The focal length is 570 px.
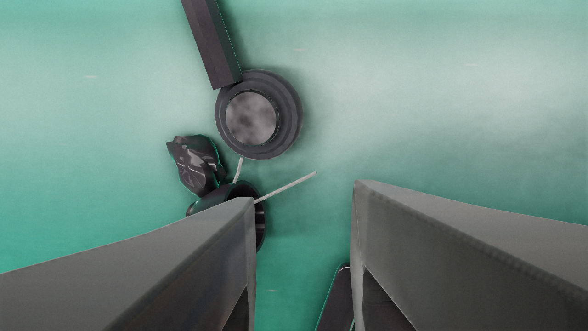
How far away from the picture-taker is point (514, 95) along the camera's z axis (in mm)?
97

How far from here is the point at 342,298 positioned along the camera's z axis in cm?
10.6

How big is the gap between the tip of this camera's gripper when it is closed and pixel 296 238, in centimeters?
2.3

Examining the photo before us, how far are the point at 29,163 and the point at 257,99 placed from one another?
5.0 cm

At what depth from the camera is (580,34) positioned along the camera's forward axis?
3.66 inches

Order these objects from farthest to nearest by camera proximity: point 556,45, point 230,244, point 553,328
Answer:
1. point 556,45
2. point 230,244
3. point 553,328

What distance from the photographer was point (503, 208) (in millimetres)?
102

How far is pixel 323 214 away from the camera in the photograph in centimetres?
10.6

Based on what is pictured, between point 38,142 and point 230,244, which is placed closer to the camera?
point 230,244

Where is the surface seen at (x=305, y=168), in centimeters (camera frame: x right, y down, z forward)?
(0.2, 0.1, 10.4)

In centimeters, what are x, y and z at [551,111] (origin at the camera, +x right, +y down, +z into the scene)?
(4.4, -0.9, 9.7)

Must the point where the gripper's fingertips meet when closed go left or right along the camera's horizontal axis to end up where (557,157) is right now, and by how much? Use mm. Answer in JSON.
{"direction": "right", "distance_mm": 44}

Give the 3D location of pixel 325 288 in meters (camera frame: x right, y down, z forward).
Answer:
(0.006, 0.024, 0.110)

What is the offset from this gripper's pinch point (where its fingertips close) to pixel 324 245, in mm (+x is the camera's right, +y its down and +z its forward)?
(5, 6, 22)

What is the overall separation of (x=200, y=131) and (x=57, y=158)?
29 millimetres

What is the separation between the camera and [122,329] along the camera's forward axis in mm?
26

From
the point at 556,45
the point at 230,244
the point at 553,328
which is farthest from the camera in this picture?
the point at 556,45

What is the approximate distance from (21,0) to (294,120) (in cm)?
5.5

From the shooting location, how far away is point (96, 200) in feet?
0.365

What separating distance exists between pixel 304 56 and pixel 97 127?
1.64 inches

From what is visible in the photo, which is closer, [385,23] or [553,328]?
[553,328]

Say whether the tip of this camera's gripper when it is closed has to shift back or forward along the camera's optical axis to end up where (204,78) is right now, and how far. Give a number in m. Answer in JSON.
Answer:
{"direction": "forward", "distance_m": 0.017}

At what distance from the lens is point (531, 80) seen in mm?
96

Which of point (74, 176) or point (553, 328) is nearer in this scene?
point (553, 328)

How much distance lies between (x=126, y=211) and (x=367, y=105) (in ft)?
0.167

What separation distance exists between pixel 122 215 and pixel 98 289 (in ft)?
0.271

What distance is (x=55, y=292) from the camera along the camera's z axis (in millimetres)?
31
